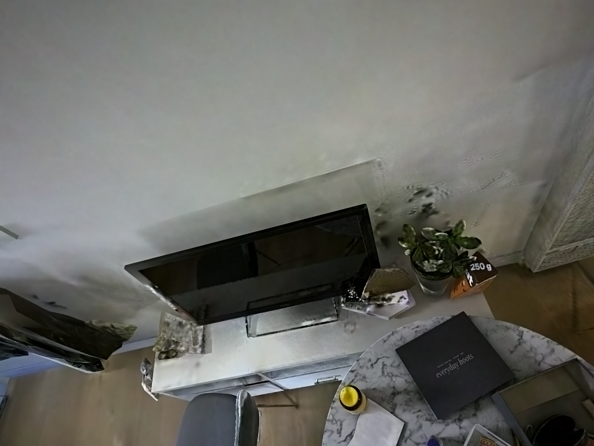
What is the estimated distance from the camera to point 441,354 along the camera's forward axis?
4.233ft

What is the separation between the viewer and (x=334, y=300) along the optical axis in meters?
1.687

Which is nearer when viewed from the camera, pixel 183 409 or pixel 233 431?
pixel 233 431

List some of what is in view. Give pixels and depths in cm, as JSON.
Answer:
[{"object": "grey box lid", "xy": [434, 363], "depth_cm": 128.1}, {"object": "potted plant", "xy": [438, 251], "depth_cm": 125.1}]

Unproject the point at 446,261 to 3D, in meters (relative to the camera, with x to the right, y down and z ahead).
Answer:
(0.547, 0.141, 1.282)

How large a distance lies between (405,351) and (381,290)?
0.908 ft

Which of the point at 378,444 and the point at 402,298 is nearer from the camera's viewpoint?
the point at 378,444

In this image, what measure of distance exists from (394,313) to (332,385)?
78.4 cm

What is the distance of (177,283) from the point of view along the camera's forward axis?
1496 millimetres

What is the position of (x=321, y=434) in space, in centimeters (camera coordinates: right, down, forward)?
(13.3, 117.1, 193.8)

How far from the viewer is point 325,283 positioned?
158.2 cm

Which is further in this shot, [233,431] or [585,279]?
[585,279]

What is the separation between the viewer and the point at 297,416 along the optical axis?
2024 millimetres

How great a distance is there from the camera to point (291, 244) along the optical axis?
1351mm

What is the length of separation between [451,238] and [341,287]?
578mm

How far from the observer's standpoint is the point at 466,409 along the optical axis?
120.9 centimetres

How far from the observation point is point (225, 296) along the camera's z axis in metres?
1.605

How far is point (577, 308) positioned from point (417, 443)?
1349 mm
